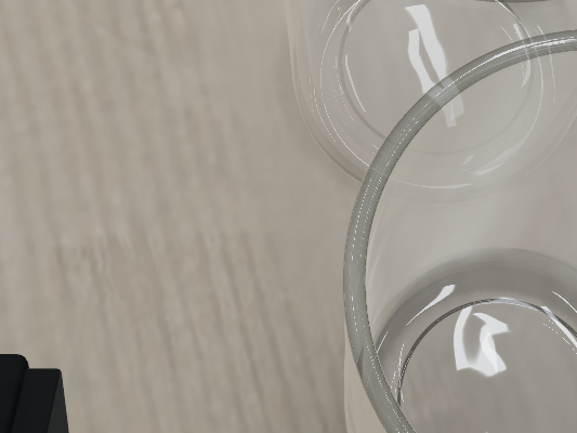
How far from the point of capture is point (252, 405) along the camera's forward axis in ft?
0.881

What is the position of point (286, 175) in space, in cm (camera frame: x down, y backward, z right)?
(-0.8, -28.1, 0.0)

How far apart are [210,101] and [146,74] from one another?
0.015 meters

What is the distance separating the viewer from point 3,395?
4.92 inches

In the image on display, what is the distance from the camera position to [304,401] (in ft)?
0.882

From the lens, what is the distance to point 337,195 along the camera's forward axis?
27.9 centimetres

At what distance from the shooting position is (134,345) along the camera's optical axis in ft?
0.892

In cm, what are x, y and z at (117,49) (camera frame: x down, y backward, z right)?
(-3.5, -28.8, -3.5)

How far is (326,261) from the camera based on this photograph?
0.905 feet

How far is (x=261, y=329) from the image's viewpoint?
27.2 cm

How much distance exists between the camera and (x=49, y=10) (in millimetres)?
291

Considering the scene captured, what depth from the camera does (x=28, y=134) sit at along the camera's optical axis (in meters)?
0.284

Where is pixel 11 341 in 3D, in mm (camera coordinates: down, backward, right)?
(24, -273, -53)
